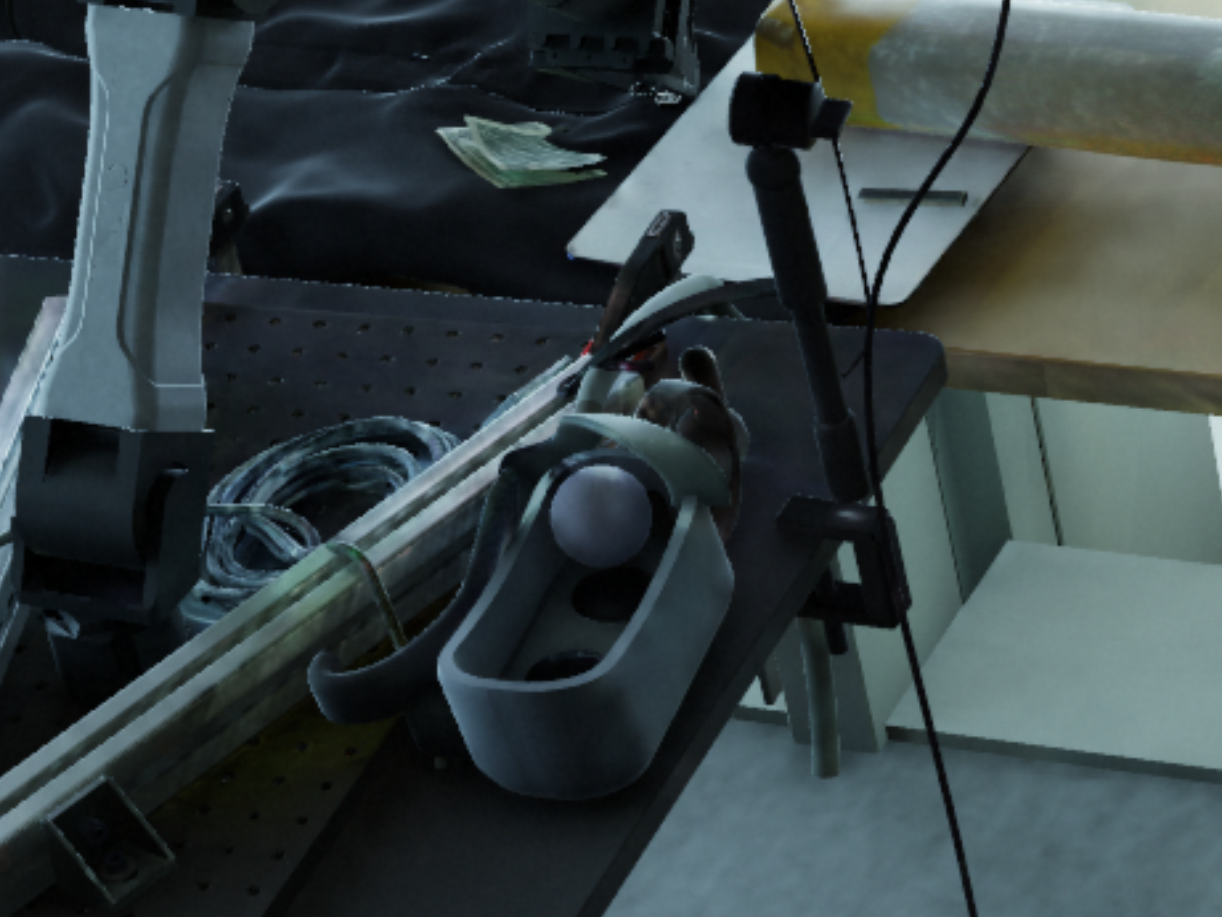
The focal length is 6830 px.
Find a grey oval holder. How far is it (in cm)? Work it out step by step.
Location: (560, 600)
Opposite edges: (457, 760), (629, 416)
Span in the image = sqrt((629 - 457)**2 + (760 - 416)**2) = 385 px
Actual span ~ 17.6 cm
Depth = focal length * actual span / span in the image = 6830 * 17.6 / 385 = 312.2 cm
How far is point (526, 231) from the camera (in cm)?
356.9
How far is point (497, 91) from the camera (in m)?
3.725
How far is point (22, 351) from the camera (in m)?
3.517
